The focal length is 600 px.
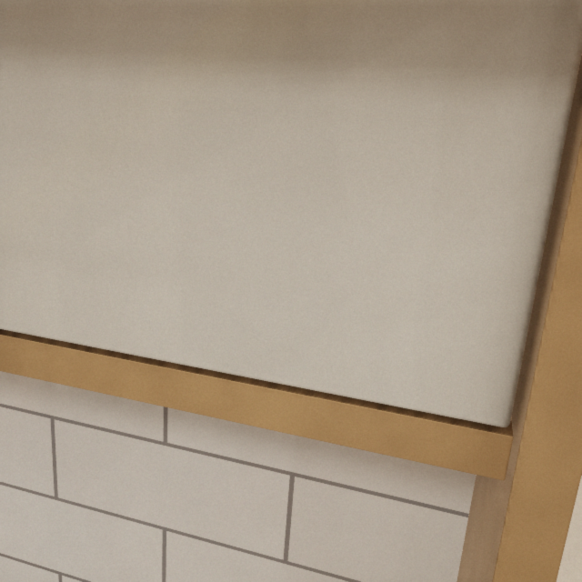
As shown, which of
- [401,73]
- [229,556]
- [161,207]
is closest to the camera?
[401,73]

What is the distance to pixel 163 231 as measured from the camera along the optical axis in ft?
0.41

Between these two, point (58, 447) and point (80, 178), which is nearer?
point (80, 178)

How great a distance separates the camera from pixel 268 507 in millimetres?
214

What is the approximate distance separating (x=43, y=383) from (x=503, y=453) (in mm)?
178

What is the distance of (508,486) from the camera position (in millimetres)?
112

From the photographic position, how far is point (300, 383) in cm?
12.5

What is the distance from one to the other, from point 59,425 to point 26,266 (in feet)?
0.38

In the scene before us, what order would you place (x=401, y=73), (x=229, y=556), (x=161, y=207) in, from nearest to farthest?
(x=401, y=73)
(x=161, y=207)
(x=229, y=556)

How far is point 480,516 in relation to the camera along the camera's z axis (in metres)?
0.15

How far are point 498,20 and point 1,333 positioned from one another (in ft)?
0.42

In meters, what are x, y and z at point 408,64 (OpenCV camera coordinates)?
(0.020, -0.039, 0.103)

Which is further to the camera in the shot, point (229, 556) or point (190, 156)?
point (229, 556)

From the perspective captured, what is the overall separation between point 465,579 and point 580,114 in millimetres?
134

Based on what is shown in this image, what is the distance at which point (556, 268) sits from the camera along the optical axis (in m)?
0.10

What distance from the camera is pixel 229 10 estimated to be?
0.11 m

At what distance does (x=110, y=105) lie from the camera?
0.12 metres

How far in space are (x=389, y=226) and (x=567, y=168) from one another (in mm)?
31

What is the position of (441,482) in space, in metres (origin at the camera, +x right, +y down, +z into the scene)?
(0.048, 0.061, 0.192)

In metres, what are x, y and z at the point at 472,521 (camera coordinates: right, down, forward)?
(0.053, 0.068, 0.177)

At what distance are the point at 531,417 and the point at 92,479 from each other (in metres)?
0.18

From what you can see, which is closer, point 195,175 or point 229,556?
point 195,175

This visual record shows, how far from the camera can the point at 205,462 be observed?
21.7cm
